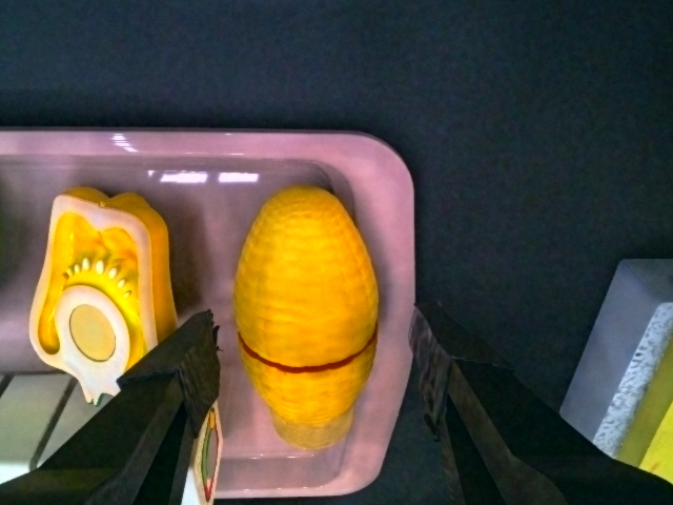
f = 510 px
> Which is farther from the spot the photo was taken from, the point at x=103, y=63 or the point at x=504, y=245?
The point at x=504, y=245
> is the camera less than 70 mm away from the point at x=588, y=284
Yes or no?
No
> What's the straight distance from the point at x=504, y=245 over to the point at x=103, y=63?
Around 119 mm
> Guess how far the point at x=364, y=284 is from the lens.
Around 123 mm
